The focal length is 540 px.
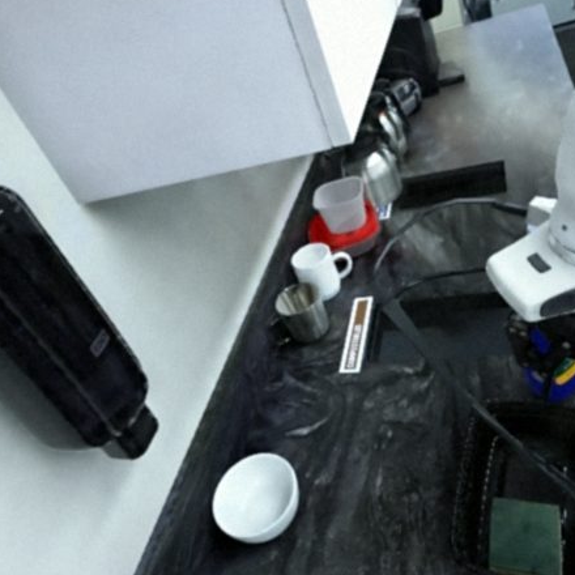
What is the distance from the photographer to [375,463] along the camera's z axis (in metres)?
0.764

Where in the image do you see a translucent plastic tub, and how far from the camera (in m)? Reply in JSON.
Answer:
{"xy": [337, 197], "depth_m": 1.176}

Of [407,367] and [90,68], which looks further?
[407,367]

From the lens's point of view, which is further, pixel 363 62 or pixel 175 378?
pixel 175 378

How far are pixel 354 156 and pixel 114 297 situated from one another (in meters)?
0.717

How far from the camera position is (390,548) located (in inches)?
26.43

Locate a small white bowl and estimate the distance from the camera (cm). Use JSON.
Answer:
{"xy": [267, 502], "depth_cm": 77.1}

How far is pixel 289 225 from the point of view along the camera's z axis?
1137 millimetres

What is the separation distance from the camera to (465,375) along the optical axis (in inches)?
32.27

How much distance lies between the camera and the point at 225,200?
930mm

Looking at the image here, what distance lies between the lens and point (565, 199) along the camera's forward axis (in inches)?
15.47

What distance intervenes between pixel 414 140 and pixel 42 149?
1093mm

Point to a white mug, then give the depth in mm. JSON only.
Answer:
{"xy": [303, 262], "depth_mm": 1088}

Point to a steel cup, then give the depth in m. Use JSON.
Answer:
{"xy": [297, 303], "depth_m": 1.032}

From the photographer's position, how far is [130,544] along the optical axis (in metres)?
0.648

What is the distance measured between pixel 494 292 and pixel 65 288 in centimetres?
72.1

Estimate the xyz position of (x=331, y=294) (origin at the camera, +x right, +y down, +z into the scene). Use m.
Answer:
(0.085, 0.012, 1.065)

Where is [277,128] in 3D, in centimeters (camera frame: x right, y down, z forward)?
(-0.9, -14.6, 49.4)

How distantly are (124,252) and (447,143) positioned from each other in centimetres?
98.2

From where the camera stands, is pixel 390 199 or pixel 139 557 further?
pixel 390 199

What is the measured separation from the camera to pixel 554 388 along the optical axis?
713mm
